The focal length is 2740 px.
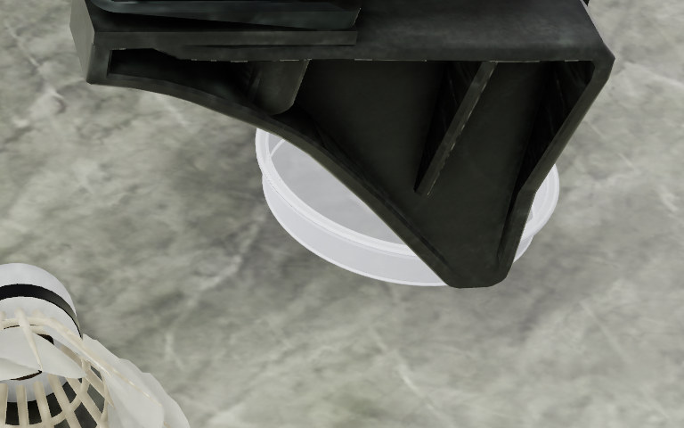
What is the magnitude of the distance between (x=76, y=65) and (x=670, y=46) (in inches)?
6.13

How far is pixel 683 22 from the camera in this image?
0.727m

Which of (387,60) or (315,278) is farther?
(315,278)

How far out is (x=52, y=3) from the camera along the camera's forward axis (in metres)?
0.712

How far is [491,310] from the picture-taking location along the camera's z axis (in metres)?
0.632

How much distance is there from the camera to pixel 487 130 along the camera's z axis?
1.788 ft

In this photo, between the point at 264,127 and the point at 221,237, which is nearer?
the point at 264,127

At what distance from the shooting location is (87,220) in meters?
0.645

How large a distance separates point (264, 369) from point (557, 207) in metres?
0.095

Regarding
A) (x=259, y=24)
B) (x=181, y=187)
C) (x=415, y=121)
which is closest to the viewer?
(x=259, y=24)

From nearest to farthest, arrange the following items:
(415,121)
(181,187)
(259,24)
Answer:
(259,24) < (415,121) < (181,187)

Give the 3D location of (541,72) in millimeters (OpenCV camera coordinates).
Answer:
(39, -28, 538)

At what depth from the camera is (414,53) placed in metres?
0.504

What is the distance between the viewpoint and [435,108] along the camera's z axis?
53.8 centimetres

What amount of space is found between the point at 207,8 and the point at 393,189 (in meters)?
0.078

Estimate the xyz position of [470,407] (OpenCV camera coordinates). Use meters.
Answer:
(0.029, 0.043, 0.607)

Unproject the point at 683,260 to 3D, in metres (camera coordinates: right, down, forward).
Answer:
(0.081, 0.011, 0.651)

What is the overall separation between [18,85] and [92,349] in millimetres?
142

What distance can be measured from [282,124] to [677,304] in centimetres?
15.9

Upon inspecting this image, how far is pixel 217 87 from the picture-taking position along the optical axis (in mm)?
506

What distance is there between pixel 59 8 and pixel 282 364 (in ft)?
0.472

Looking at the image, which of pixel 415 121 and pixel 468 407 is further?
pixel 468 407

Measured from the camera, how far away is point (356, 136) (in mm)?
538
